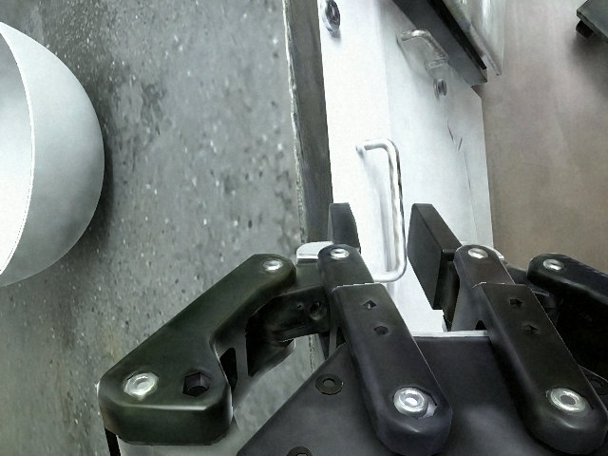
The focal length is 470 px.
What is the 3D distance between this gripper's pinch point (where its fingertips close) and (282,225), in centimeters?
7.9

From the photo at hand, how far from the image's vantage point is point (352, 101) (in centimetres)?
36.6

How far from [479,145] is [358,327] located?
82.5 cm

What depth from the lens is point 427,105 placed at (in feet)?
1.83

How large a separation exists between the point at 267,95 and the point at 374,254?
181 mm

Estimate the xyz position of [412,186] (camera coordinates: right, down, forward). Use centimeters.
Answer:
(11.4, -4.3, 48.7)

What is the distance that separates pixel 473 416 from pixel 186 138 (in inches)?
9.24

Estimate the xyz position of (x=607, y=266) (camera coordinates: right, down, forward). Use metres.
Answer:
(0.584, 0.074, 0.896)

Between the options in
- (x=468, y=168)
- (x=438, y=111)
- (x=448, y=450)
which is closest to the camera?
(x=448, y=450)

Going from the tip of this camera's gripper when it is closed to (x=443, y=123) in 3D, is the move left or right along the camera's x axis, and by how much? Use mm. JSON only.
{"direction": "right", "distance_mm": 158}

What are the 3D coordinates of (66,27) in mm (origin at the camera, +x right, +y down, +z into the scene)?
(-168, -143, 331)

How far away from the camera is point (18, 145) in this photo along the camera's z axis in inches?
14.11

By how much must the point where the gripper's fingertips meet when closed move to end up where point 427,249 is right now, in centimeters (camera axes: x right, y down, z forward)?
(1.2, 0.8, -2.3)

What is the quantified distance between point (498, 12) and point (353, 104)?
1.618 feet

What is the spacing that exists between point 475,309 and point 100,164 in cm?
25.2

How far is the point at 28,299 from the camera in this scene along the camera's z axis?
1.203 ft

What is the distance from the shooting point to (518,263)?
3.204ft

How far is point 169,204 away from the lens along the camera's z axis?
28.4cm

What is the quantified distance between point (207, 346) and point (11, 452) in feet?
1.33

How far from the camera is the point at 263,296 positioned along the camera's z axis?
0.369 feet

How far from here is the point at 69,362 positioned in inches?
13.45

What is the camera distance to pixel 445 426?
71 millimetres

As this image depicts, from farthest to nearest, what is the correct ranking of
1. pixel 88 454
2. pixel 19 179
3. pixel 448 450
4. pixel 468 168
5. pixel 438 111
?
pixel 468 168
pixel 438 111
pixel 19 179
pixel 88 454
pixel 448 450

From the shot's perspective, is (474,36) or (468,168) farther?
(468,168)

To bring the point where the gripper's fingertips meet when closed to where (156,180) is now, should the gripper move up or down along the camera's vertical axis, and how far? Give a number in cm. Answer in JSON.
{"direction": "up", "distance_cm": 2.9}

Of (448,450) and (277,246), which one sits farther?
(277,246)

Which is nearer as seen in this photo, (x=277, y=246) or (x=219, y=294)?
(x=219, y=294)
